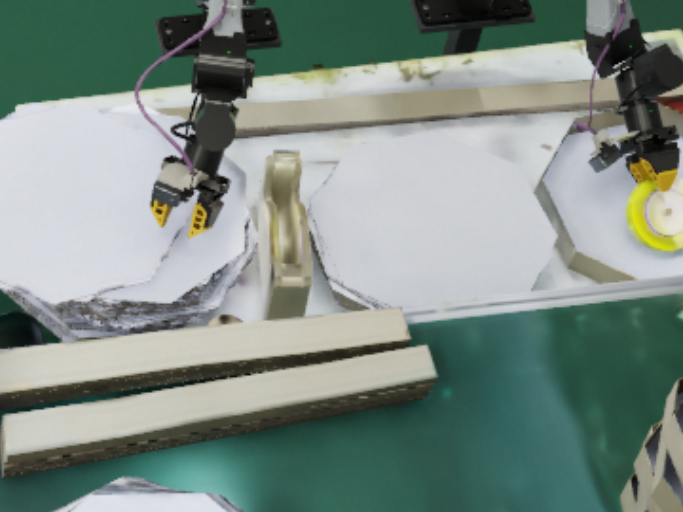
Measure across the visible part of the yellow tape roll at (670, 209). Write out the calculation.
Physical span: about 9.9 cm
Opposite edges: (664, 191), (664, 251)
Apparent span = 251 - 191 = 60 px
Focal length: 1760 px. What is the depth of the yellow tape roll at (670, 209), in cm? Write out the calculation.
Distance = focal length * physical span / apparent span = 1760 * 9.9 / 60 = 290.4 cm
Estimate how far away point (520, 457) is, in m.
2.425
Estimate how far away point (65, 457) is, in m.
2.355
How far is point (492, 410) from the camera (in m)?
2.466
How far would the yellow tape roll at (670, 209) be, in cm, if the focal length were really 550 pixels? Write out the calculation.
Distance = focal length * physical span / apparent span = 550 * 9.9 / 60 = 90.8 cm
